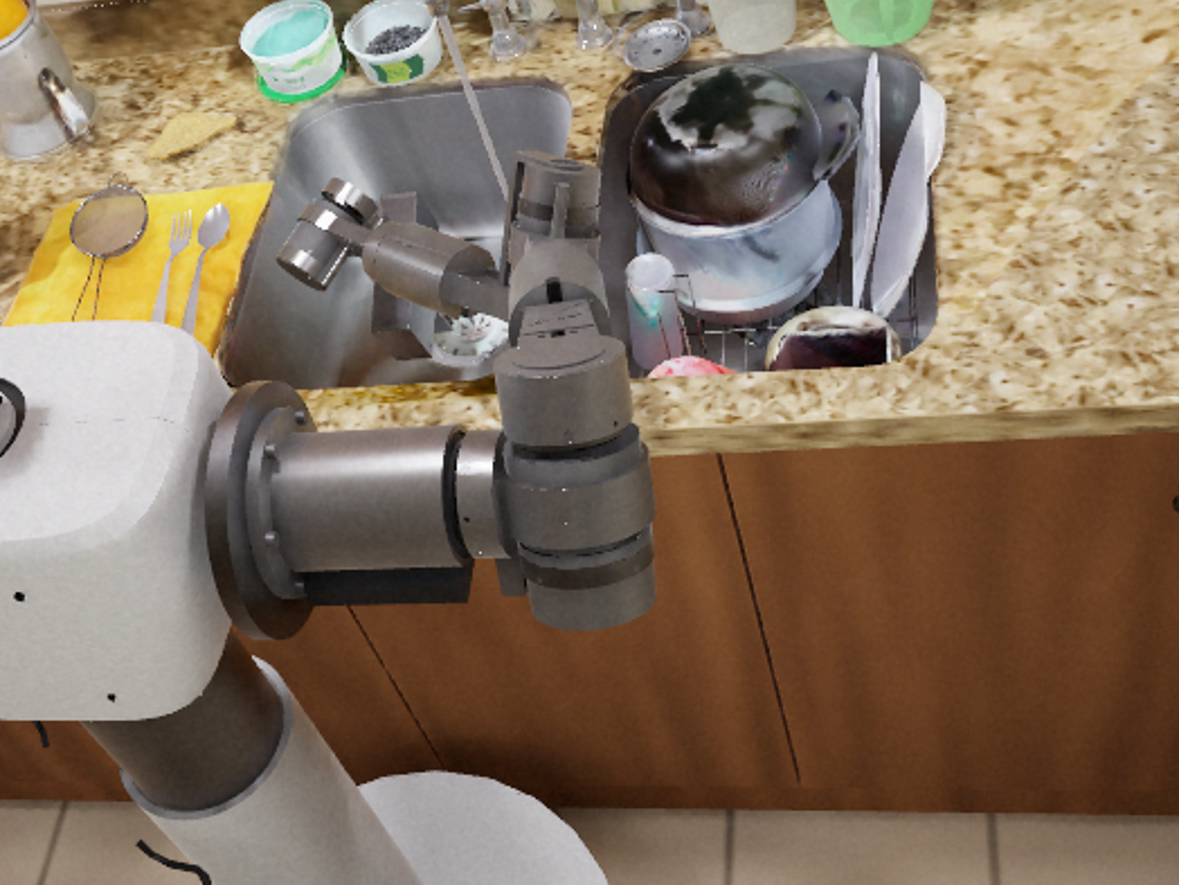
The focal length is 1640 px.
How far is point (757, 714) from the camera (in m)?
1.928
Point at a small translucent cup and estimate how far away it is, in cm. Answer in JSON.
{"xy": [649, 271], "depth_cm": 172.5}
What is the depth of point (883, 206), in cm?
188.3
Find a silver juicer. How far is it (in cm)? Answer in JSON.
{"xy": [48, 95], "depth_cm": 195.9}
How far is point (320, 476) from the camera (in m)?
1.063
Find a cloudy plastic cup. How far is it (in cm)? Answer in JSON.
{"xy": [759, 19], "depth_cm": 174.7}
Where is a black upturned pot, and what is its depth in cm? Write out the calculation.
Pixel: (687, 152)
Edges: (639, 121), (818, 183)
Size in pixels = sqrt((818 - 639)^2 + (183 - 121)^2) = 189 px
Physical size ≈ 20.2 cm
Distance from the camera = focal length * physical size / size in pixels = 1640 * 20.2 / 189 = 175.3 cm
